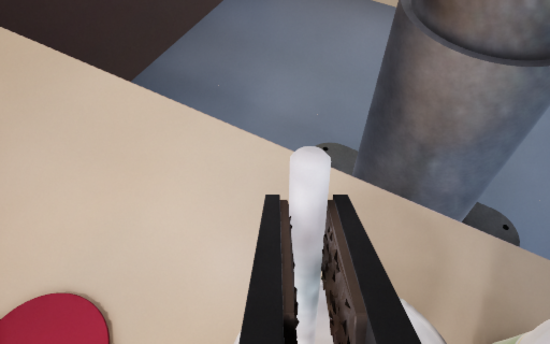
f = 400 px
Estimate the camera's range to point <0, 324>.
That's 11.4 in.

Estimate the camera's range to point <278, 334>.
That's 2.6 in.

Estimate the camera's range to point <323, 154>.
That's 3.8 in.

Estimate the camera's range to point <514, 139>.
That's 14.0 in.

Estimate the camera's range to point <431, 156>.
That's 14.9 in.

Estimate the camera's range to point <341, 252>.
That's 3.4 in.

